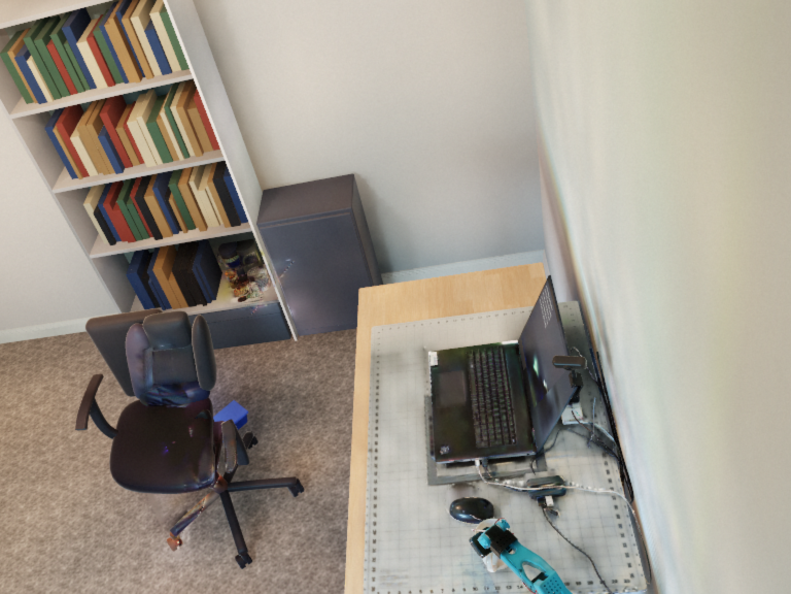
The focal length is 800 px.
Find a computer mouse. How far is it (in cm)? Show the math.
Pixel: (475, 513)
Edges: (449, 510), (494, 510)
Apparent span = 494 - 449 = 45 px
Real span ≈ 10.9 cm
Distance from the camera = focal length × real span / apparent span = 800 × 10.9 / 45 = 193.8 cm
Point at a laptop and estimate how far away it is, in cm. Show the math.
Pixel: (528, 390)
Edges: (433, 434), (568, 348)
Apparent span = √((568 - 433)² + (434 - 348)²) = 160 px
Real span ≈ 43.6 cm
Distance from the camera = focal length × real span / apparent span = 800 × 43.6 / 160 = 218.0 cm
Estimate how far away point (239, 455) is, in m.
2.711
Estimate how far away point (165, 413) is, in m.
3.137
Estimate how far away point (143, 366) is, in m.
3.038
